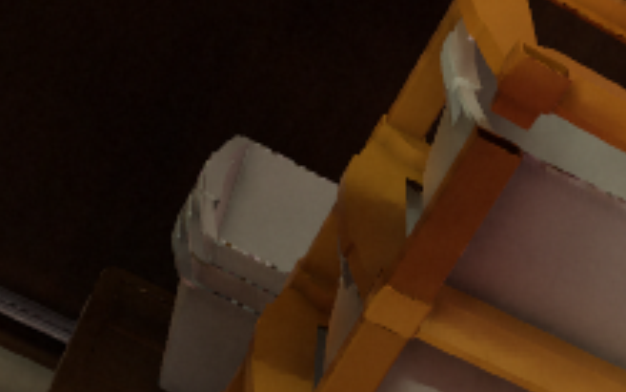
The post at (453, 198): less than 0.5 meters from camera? No
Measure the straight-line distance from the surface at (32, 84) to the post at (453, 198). About 0.96 meters.
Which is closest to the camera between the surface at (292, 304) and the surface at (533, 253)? The surface at (533, 253).
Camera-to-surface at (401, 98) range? Roughly 1.30 meters.
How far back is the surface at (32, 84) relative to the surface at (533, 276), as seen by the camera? Just about 0.80 meters.
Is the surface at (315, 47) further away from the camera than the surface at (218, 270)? Yes
